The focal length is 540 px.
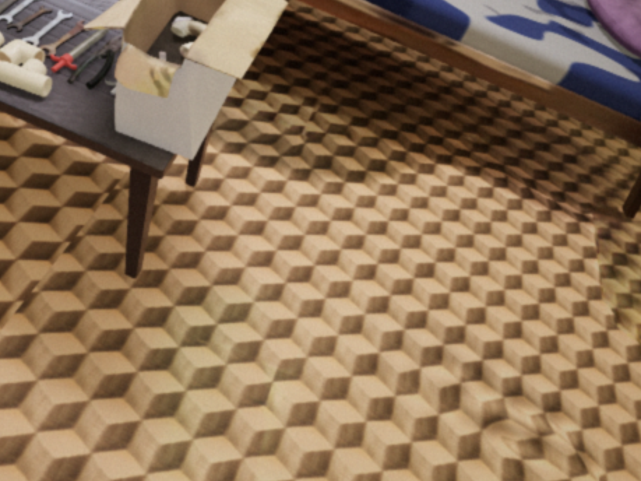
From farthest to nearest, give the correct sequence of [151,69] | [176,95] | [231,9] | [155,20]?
[155,20] > [231,9] > [176,95] > [151,69]

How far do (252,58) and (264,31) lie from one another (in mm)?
84

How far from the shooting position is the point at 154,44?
0.981 m

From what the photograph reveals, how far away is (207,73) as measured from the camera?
90.9 cm

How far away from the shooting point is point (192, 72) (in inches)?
32.79

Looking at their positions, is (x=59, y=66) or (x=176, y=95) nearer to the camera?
(x=176, y=95)

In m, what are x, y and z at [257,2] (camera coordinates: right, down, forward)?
(-0.115, -0.434, 0.945)

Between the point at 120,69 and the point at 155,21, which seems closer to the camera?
the point at 120,69

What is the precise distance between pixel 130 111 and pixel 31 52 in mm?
243

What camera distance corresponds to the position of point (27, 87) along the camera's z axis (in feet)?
2.970

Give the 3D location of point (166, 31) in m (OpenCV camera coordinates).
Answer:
(-0.303, -0.412, 1.016)

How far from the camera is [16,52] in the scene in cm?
92.6

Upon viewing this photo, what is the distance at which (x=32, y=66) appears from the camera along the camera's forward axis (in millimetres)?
916

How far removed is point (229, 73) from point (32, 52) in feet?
1.354

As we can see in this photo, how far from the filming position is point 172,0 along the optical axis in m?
1.021

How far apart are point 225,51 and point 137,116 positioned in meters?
0.195

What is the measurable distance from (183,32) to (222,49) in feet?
0.714

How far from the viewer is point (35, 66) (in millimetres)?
919

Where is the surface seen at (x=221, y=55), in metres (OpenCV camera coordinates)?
(-0.158, -0.294, 0.827)

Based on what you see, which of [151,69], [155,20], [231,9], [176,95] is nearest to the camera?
[151,69]

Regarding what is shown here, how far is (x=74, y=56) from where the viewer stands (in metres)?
1.002

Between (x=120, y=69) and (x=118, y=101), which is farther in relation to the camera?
(x=118, y=101)
